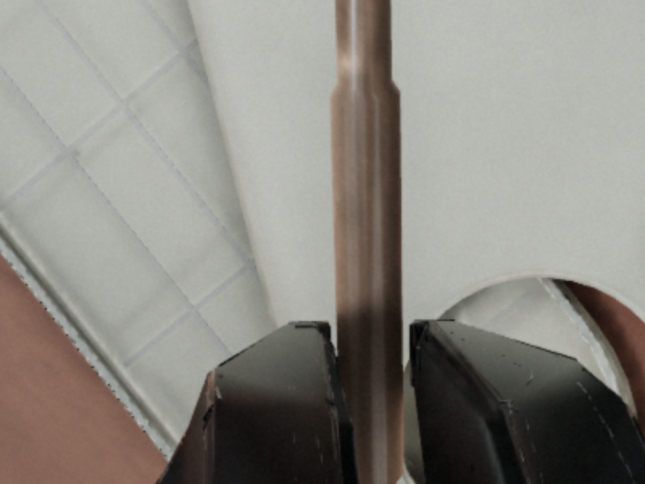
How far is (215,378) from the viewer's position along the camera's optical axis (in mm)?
81

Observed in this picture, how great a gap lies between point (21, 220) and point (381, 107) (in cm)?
8.9

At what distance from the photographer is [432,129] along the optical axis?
0.158 meters

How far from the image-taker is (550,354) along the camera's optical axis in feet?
0.289

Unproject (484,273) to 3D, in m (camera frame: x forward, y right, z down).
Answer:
(0.158, 0.020, 0.004)

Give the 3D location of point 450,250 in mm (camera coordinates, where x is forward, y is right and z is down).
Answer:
(158, 16, 1)

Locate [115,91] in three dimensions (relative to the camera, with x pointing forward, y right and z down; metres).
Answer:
(0.167, -0.027, -0.020)

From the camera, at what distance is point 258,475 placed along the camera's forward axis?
2.66 inches

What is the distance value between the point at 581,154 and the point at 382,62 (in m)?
0.069

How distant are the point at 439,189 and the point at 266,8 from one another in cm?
3.1

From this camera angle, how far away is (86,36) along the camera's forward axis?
0.548 feet

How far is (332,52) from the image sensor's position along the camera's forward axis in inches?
6.22

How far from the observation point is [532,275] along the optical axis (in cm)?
15.8

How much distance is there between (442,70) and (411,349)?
0.062m

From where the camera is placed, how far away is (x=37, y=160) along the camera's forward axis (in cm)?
16.9

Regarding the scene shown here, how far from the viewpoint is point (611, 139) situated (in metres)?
0.156

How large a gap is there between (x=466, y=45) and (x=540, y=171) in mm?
18
